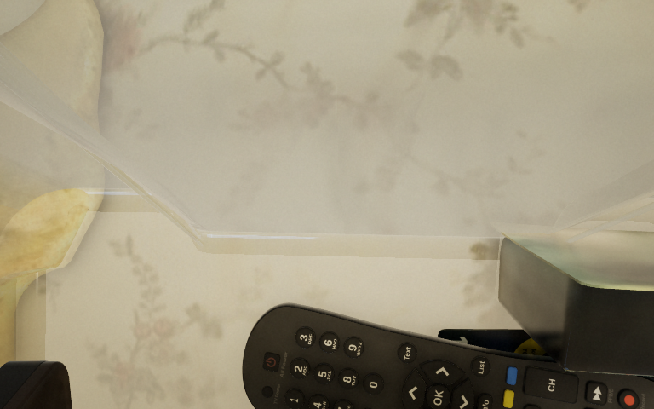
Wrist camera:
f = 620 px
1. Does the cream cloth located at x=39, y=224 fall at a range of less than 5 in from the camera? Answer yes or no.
no
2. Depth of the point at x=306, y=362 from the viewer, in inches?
10.2 in
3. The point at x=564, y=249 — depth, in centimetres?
24.8 cm
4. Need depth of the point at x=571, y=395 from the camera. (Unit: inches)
9.8 in
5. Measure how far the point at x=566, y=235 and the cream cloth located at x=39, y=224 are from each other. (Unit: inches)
9.4 in
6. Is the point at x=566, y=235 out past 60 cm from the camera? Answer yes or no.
no
